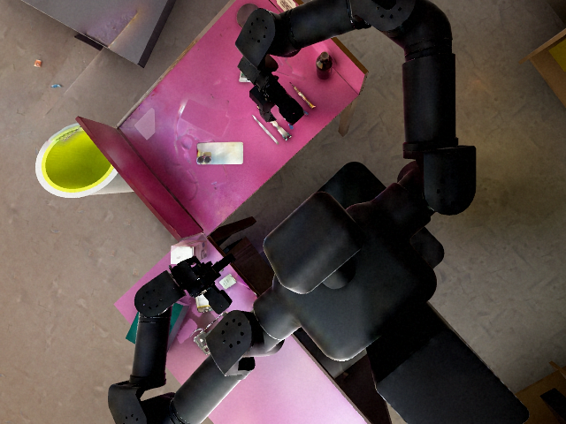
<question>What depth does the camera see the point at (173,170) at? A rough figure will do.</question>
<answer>1.15 m.</answer>
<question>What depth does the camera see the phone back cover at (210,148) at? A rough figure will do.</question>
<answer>1.12 m.</answer>
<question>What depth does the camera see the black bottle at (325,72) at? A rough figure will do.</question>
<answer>0.99 m.</answer>
